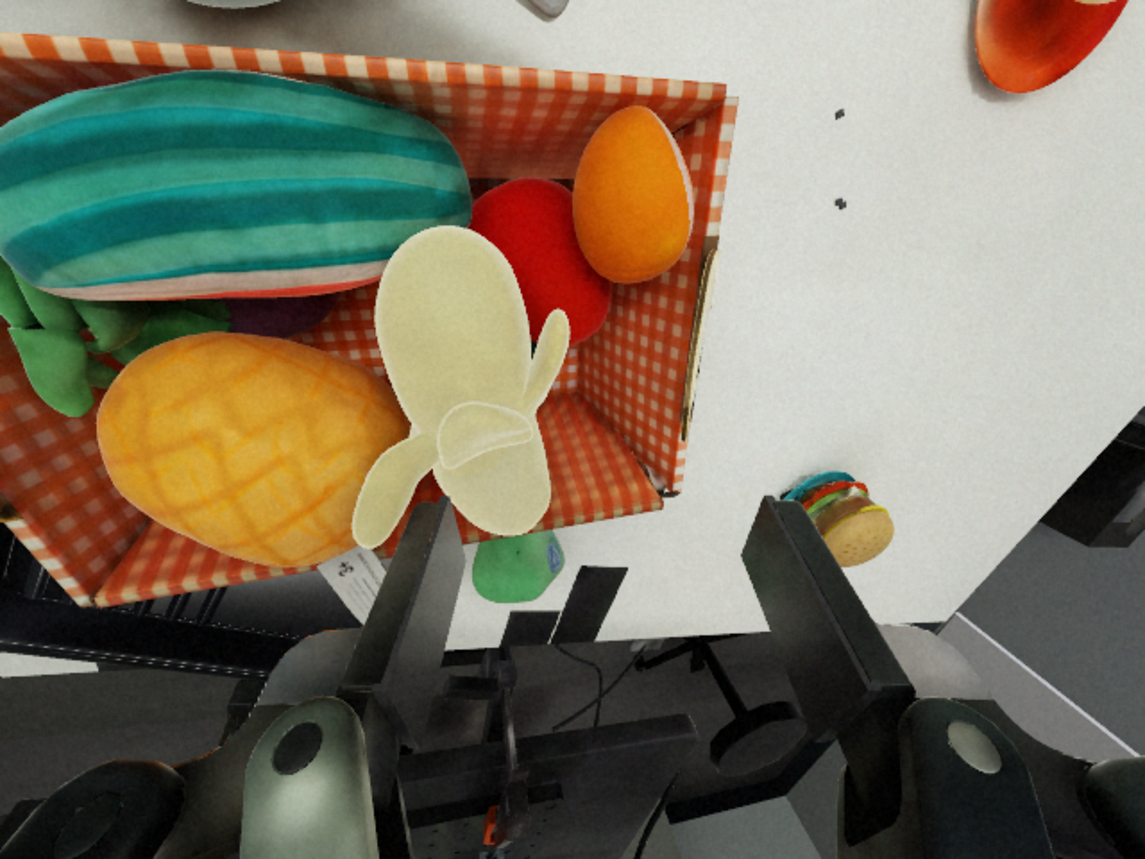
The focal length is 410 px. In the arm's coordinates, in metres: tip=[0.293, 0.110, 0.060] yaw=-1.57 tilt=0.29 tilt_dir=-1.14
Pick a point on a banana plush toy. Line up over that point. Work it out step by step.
Banana plush toy: pixel (464, 387)
Spot straight below the gripper: (545, 392)
Error right in the image ≈ -0.030 m
Error up in the image ≈ 0.010 m
Image right, in the arm's axes = (cos(yaw), sin(yaw)) = (cos(-1.57), sin(-1.57)) = (0.001, -1.000)
Image up, in the arm's axes = (-sin(yaw), cos(yaw)) = (1.000, 0.001)
Move = error right × image right + error up × image up = -0.030 × (0.001, -1.000) + 0.010 × (1.000, 0.001) = (0.010, 0.030) m
Target = tip + move = (0.293, 0.110) + (0.010, 0.030) = (0.303, 0.140) m
Length of the move = √(0.010² + 0.030²) = 0.032 m
Lined up already (within 0.02 m)? 0.032 ≥ 0.02, so no
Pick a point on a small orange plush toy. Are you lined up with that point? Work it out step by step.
Small orange plush toy: pixel (627, 195)
Spot straight below the gripper: (545, 392)
Error right in the image ≈ 0.029 m
Error up in the image ≈ 0.065 m
Image right, in the arm's axes = (cos(yaw), sin(yaw)) = (cos(-1.57), sin(-1.57)) = (0.001, -1.000)
Image up, in the arm's axes = (-sin(yaw), cos(yaw)) = (1.000, 0.001)
Move = error right × image right + error up × image up = 0.029 × (0.001, -1.000) + 0.065 × (1.000, 0.001) = (0.065, -0.029) m
Target = tip + move = (0.293, 0.110) + (0.065, -0.029) = (0.358, 0.081) m
Length of the move = √(0.065² + (-0.029)²) = 0.071 m
Lined up (within 0.02 m)? 0.071 ≥ 0.02, so no
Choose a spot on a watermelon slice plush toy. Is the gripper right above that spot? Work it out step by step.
Watermelon slice plush toy: pixel (169, 217)
Spot straight below the gripper: (545, 392)
Error right in the image ≈ -0.091 m
Error up in the image ≈ 0.061 m
Image right, in the arm's axes = (cos(yaw), sin(yaw)) = (cos(-1.57), sin(-1.57)) = (0.001, -1.000)
Image up, in the arm's axes = (-sin(yaw), cos(yaw)) = (1.000, 0.001)
Move = error right × image right + error up × image up = -0.091 × (0.001, -1.000) + 0.061 × (1.000, 0.001) = (0.061, 0.091) m
Target = tip + move = (0.293, 0.110) + (0.061, 0.091) = (0.354, 0.201) m
Length of the move = √(0.061² + 0.091²) = 0.110 m
Lined up (within 0.02 m)? 0.110 ≥ 0.02, so no
